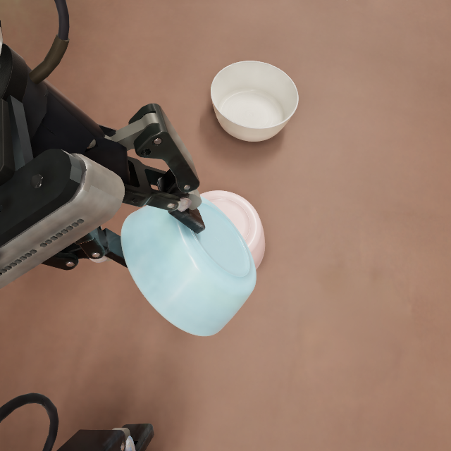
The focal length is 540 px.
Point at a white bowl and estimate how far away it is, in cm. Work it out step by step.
Pixel: (235, 92)
Edges: (222, 128), (281, 69)
Size in pixels = √((281 - 222)² + (128 - 69)²) = 83 px
Physical size ≈ 12.0 cm
Distance = focal length · physical size / size in pixels = 540 · 12.0 / 83 = 78.1 cm
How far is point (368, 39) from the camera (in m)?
0.86
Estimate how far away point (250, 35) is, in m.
0.84
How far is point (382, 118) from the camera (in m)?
0.79
